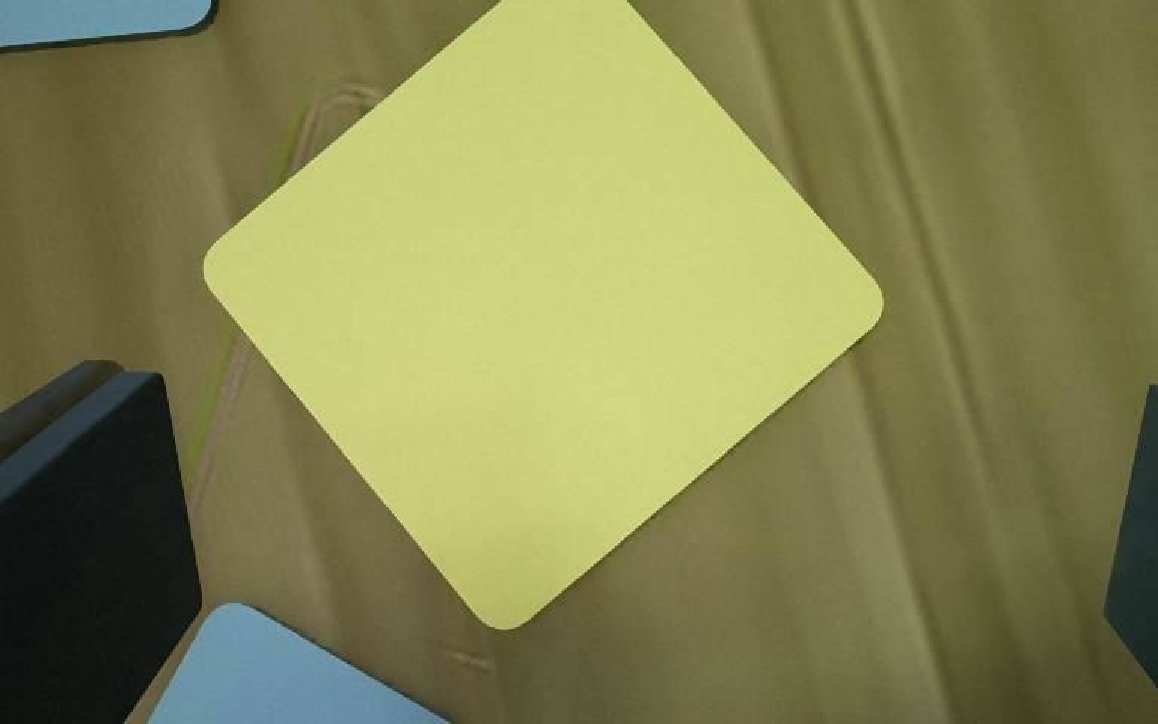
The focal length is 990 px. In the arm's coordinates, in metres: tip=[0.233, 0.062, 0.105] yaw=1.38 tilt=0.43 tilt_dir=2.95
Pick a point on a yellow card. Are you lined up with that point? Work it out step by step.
Yellow card: at (448, 242)
Spot straight below the gripper: (633, 463)
Error right in the image ~ -0.029 m
Error up in the image ~ 0.033 m
Image right, in the arm's axes = (cos(yaw), sin(yaw)) = (cos(1.38), sin(1.38)) = (0.190, 0.982)
Image up, in the arm's axes = (-sin(yaw), cos(yaw)) = (-0.982, 0.190)
Move = error right * image right + error up * image up = -0.029 * (0.190, 0.982) + 0.033 * (-0.982, 0.190) = (-0.038, -0.022) m
Target = tip + move = (0.233, 0.062) + (-0.038, -0.022) = (0.195, 0.040) m
Length of the move = sqrt((-0.038)**2 + (-0.022)**2) = 0.044 m
Lined up (within 0.02 m)? 0.044 >= 0.02, so no
